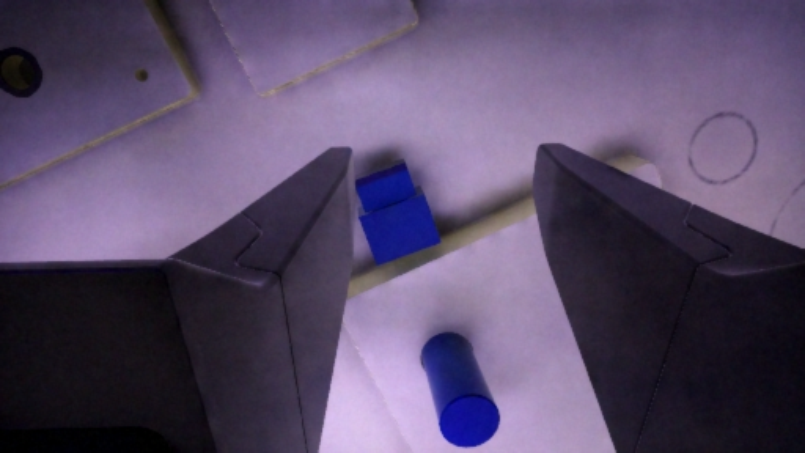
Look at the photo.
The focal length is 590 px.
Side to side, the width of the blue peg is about 15mm.
